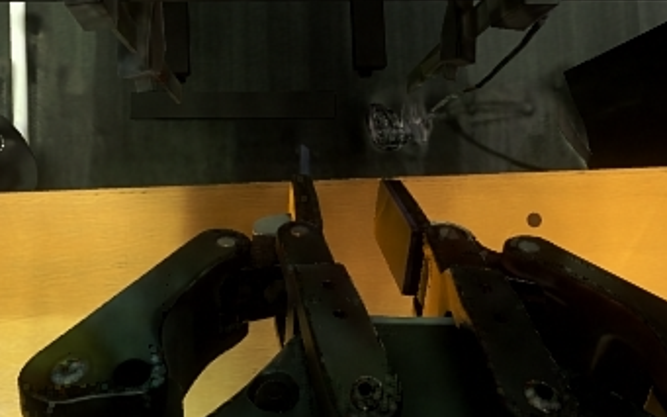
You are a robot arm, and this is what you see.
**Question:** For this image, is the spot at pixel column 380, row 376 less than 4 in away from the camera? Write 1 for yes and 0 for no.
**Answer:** 1

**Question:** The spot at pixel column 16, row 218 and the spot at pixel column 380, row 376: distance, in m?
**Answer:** 0.246 m

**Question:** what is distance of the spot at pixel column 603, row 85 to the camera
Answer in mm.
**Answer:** About 1071 mm from the camera.

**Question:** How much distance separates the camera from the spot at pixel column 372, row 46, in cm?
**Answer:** I'd estimate 103.8 cm.

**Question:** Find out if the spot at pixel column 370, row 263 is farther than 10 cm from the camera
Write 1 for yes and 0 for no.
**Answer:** 1

